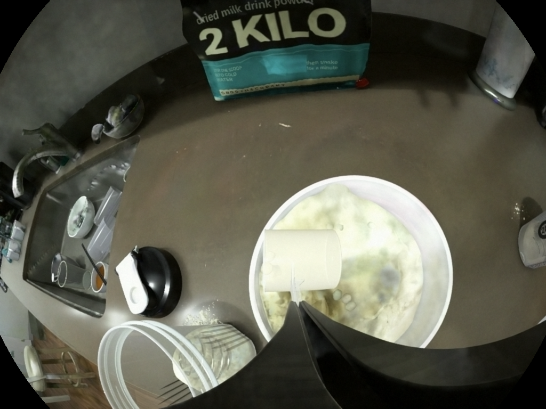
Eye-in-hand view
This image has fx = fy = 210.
The measuring scoop at [311, 250] has a depth from the camera of 4.9 inches.
Looking at the black shaker lid at [142, 285] and the white bowl at [428, 308], the one further back is the black shaker lid.
For the spot at [47, 251] versus the clear cup at [69, 279], closer to the camera is the clear cup at [69, 279].
From the camera's viewpoint, the farther of the spot at [110, 105] and the spot at [270, 23] is the spot at [110, 105].
The distance from the camera to the spot at [298, 204] comes out to 6.9 inches.
The depth at the spot at [178, 38] is 12.9 inches.
